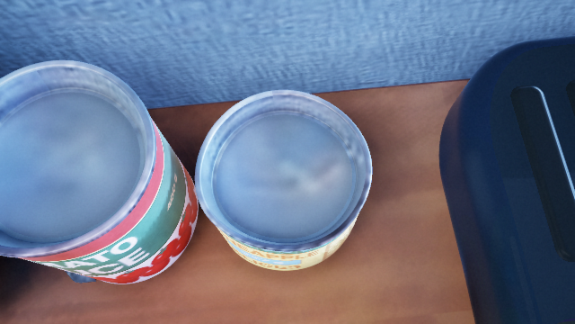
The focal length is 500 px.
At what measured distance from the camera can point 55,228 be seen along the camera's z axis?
0.161 metres

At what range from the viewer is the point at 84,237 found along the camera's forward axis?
15.0cm

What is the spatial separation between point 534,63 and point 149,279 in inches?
7.60

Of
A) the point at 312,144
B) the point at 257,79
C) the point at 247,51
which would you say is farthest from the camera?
the point at 257,79

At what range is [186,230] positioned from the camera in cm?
21.9

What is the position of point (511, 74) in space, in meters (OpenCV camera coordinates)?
(0.095, -0.037, 0.209)

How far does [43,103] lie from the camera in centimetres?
17.7

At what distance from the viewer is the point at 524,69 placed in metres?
0.210

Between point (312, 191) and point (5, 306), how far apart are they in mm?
149

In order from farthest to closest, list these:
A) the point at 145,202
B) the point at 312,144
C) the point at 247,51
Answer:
the point at 247,51, the point at 312,144, the point at 145,202

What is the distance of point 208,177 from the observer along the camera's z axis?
0.188 m

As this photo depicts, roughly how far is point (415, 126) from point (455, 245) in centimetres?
6.1

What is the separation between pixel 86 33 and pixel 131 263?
92 millimetres

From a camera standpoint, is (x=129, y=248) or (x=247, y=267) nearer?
(x=129, y=248)

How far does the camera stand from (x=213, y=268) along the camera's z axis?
0.227m

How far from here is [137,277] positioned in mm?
215

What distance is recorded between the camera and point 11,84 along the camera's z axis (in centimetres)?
17.1

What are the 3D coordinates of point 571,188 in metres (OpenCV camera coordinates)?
(0.110, 0.010, 0.191)

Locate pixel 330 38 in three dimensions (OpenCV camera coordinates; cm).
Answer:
(1.9, -5.4, 21.7)

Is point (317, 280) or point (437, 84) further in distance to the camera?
point (437, 84)

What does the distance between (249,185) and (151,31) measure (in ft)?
0.243

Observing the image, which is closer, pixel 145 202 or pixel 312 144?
pixel 145 202
